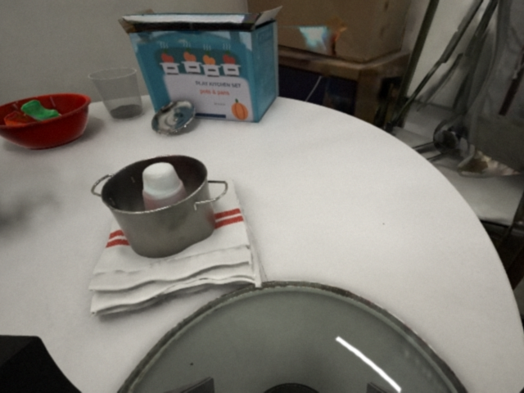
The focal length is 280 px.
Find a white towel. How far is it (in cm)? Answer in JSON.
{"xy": [228, 244], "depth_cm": 27.9}
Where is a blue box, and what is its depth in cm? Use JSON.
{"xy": [165, 45], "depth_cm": 51.9}
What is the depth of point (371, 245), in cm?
30.8
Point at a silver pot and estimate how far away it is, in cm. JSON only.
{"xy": [200, 225], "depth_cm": 27.5}
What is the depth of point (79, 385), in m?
0.205
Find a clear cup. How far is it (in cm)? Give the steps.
Location: (124, 83)
Edge pixels: (111, 67), (120, 119)
Apparent size = sqrt((120 - 111)**2 + (119 - 67)**2) = 53 px
True size ~ 11.5 cm
Depth = focal length * true size / apparent size = 280 * 11.5 / 53 = 60.8 cm
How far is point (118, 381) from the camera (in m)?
0.206
